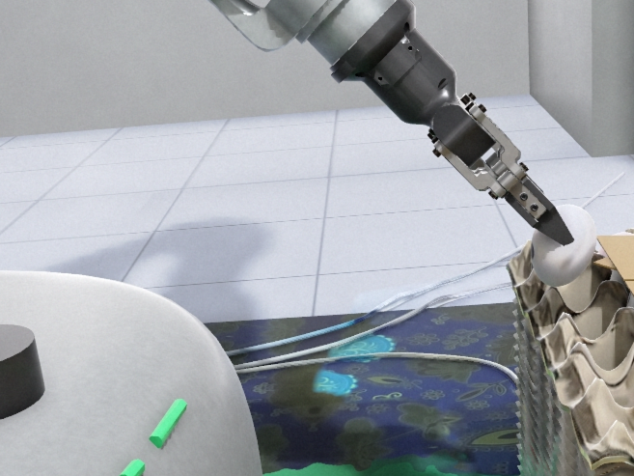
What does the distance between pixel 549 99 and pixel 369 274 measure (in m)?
1.19

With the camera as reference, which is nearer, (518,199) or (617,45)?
(518,199)

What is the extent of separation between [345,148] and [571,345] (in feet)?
5.53

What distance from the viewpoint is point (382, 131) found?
247.3cm

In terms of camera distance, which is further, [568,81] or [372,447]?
[568,81]

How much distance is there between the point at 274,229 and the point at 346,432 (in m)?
0.78

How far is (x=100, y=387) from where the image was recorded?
0.54 m

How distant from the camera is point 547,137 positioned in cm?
224.1

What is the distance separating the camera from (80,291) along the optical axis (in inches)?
26.91

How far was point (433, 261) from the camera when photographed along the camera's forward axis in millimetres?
1504

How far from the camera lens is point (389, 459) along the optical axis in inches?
37.00

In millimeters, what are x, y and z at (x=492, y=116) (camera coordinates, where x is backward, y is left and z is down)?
(-2532, -444, -307)

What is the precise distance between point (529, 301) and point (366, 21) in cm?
25.7

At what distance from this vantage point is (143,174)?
7.424 ft

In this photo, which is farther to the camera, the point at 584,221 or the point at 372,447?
the point at 372,447

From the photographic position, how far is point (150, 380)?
21.89 inches

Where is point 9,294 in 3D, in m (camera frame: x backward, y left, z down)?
(-0.685, 0.209, 0.039)
